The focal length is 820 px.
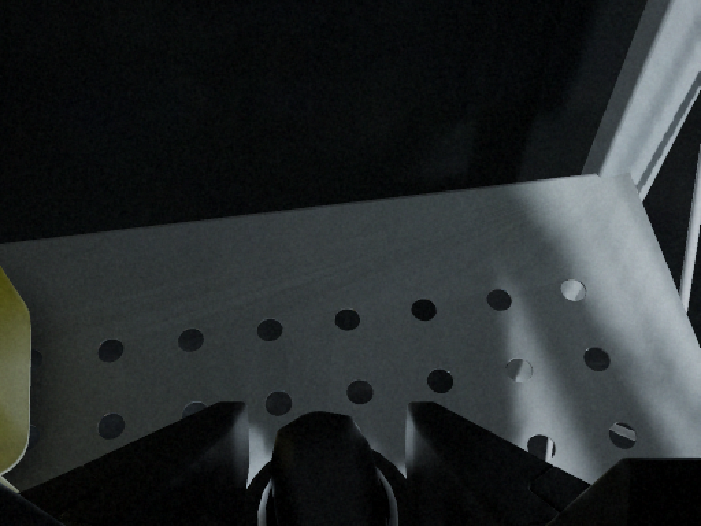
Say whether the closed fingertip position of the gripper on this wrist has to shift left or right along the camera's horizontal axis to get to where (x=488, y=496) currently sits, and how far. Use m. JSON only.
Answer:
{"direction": "right", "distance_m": 0.018}

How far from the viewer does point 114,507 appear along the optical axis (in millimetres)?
72

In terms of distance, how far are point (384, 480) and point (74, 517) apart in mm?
53

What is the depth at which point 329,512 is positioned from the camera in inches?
3.73

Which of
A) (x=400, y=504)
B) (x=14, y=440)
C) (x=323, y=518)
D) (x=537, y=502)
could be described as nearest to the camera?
(x=537, y=502)

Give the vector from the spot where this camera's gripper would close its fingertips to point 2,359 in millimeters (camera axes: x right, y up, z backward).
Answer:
(-89, 0, -103)

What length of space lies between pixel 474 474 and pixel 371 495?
0.02m

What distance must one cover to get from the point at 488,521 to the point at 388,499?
0.04m

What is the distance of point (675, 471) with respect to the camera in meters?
0.04

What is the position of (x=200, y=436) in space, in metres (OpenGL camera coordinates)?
(-0.018, -0.020, -0.096)

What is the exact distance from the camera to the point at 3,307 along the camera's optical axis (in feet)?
0.76

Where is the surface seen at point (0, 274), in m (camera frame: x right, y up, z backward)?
(-0.099, -0.003, -0.232)

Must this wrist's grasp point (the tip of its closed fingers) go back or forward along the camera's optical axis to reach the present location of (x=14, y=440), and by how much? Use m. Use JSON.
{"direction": "forward", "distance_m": 0.108}

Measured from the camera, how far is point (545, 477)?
0.08m

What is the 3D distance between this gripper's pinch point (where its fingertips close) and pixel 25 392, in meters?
0.15

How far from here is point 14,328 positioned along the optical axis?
23.8 cm

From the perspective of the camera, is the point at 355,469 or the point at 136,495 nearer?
the point at 136,495

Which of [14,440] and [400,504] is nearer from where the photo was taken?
[400,504]

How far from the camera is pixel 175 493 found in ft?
0.27

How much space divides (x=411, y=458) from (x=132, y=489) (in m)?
0.04

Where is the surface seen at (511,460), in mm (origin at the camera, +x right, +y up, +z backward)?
(17, -21, -86)

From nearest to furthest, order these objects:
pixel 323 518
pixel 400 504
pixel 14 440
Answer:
pixel 323 518 < pixel 400 504 < pixel 14 440

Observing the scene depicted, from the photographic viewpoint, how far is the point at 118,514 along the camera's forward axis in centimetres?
7.0

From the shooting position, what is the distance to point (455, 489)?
0.08 m

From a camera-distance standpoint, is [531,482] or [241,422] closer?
[531,482]
